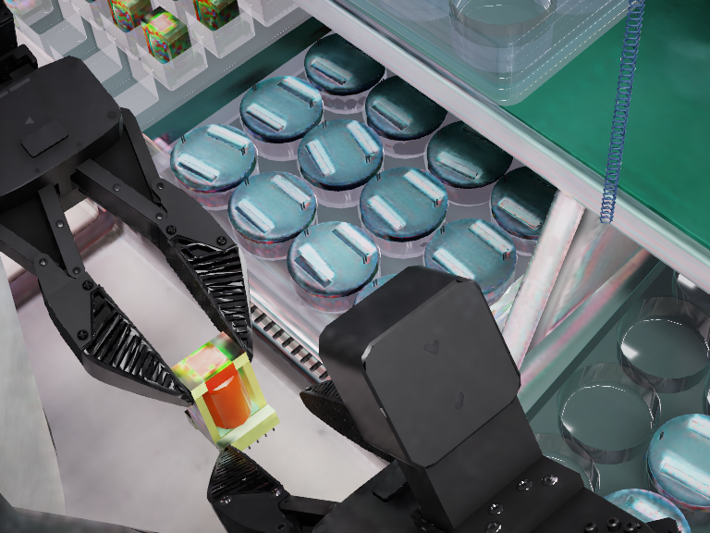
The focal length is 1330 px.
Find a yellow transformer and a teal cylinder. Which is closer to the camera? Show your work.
Yellow transformer: at (214, 384), depth ≈ 61.8 cm
Teal cylinder: at (324, 145), depth ≈ 95.3 cm
Compare the depths: 61.8 < 95.3
Answer: yellow transformer
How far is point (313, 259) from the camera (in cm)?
89.4
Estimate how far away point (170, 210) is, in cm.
64.0
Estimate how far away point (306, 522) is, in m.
0.535
